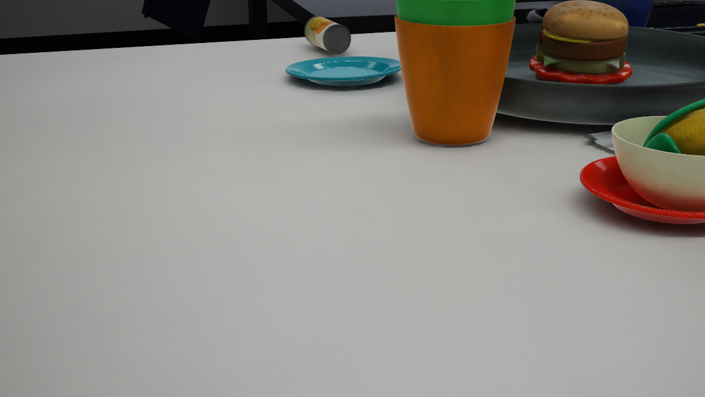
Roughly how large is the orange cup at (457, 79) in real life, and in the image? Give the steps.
Physical size ≈ 6.6 cm
Edges: (402, 78), (504, 80)
Size in pixels = √((504 − 402)² + (80 − 78)²) = 102 px
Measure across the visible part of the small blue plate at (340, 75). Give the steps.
Physical size ≈ 9.6 cm
Edges: (285, 71), (399, 71)
Size in pixels = 399 − 285 = 114 px
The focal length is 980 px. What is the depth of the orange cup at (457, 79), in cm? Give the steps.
Depth = focal length × physical size / size in pixels = 980 × 6.6 / 102 = 63.4 cm
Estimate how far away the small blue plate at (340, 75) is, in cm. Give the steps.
Depth = focal length × physical size / size in pixels = 980 × 9.6 / 114 = 82.5 cm
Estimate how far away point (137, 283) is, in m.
0.434
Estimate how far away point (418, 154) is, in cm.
62.2
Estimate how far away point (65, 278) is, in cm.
43.9
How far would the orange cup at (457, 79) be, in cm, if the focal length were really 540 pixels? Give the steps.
Depth = focal length × physical size / size in pixels = 540 × 6.6 / 102 = 34.9 cm
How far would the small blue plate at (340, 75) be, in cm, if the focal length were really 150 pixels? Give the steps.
Depth = focal length × physical size / size in pixels = 150 × 9.6 / 114 = 12.6 cm
